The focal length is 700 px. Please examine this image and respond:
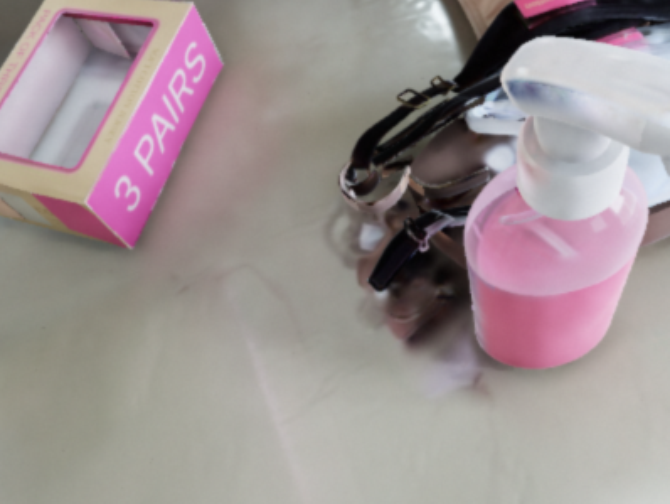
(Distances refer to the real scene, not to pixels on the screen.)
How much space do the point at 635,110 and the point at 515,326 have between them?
0.382ft

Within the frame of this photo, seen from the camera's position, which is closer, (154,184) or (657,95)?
(657,95)

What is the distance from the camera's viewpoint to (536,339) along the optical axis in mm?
250

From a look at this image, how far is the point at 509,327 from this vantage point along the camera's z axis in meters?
0.245

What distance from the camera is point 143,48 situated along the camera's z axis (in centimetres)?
35.0

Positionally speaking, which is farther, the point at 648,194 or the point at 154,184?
the point at 154,184

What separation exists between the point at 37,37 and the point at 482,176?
24.9 centimetres

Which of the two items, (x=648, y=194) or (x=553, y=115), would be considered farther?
(x=648, y=194)

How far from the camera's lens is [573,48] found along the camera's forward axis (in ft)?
0.493

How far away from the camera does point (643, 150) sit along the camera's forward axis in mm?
143

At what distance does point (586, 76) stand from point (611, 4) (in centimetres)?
17.2

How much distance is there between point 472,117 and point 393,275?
0.070 meters

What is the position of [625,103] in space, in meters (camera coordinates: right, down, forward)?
(0.058, -0.029, 0.139)

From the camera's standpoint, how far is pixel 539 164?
6.90 inches

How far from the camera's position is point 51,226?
0.367 m

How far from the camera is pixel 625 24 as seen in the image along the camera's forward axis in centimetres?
28.9

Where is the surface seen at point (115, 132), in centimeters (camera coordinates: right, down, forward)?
(-10.3, -5.6, 32.9)

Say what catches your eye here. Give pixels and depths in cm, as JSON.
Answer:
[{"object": "pink spray bottle", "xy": [522, 265], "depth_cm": 20.1}]
